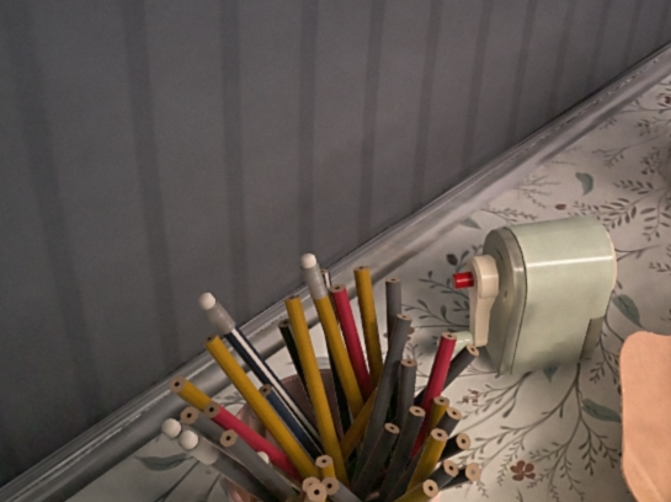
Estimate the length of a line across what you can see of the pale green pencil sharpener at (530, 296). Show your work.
Real size ≈ 8.5 cm
Edges: (470, 305), (614, 286)
Apparent size = √((614 - 470)² + (305 - 286)²) = 145 px
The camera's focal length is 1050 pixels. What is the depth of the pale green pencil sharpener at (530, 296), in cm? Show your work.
Depth = focal length · real size / apparent size = 1050 · 8.5 / 145 = 61.6 cm
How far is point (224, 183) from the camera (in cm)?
59.8
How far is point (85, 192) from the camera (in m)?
0.517
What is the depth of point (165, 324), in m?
0.620
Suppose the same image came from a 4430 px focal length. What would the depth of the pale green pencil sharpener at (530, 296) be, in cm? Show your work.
Depth = focal length · real size / apparent size = 4430 · 8.5 / 145 = 259.7 cm
